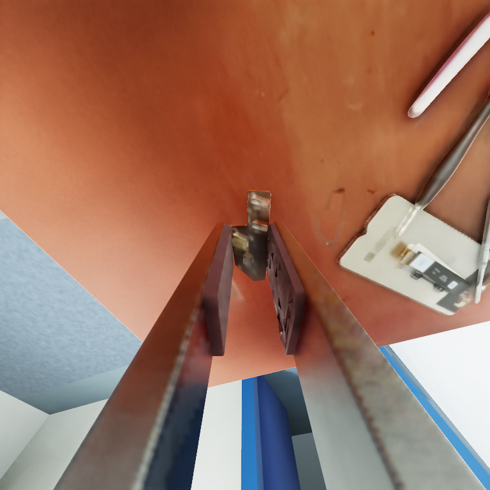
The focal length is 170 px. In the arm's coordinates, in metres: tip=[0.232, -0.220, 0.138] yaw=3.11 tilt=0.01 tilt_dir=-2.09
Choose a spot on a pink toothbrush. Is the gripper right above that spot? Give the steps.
Pink toothbrush: at (453, 66)
Spot straight below the gripper: (246, 207)
Offset right in the picture ~ 0.120 m
Offset up in the picture ~ 0.082 m
Picture right, in the arm's axes = (cos(yaw), sin(yaw)) = (cos(3.11), sin(3.11)) = (-1.000, 0.032)
Picture up, in the arm's axes = (-sin(yaw), cos(yaw)) = (-0.032, -1.000)
Move = offset right * picture right + offset up * picture up = 0.120 * (-1.000, 0.032) + 0.082 * (-0.032, -1.000) = (-0.123, -0.078) m
New position = tip + move = (0.232, -0.220) + (-0.123, -0.078) = (0.109, -0.298) m
Distance to move = sqrt((-0.123)**2 + (-0.078)**2) = 0.146 m
Lined up (within 0.02 m)? 0.146 >= 0.02, so no
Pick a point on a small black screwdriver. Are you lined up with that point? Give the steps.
Small black screwdriver: at (457, 155)
Spot straight below the gripper: (246, 207)
Offset right in the picture ~ 0.147 m
Offset up in the picture ~ 0.036 m
Picture right, in the arm's axes = (cos(yaw), sin(yaw)) = (cos(3.11), sin(3.11)) = (-1.000, 0.032)
Picture up, in the arm's axes = (-sin(yaw), cos(yaw)) = (-0.032, -1.000)
Move = offset right * picture right + offset up * picture up = 0.147 * (-1.000, 0.032) + 0.036 * (-0.032, -1.000) = (-0.148, -0.031) m
New position = tip + move = (0.232, -0.220) + (-0.148, -0.031) = (0.084, -0.251) m
Distance to move = sqrt((-0.148)**2 + (-0.031)**2) = 0.151 m
Lined up (within 0.02 m)? 0.151 >= 0.02, so no
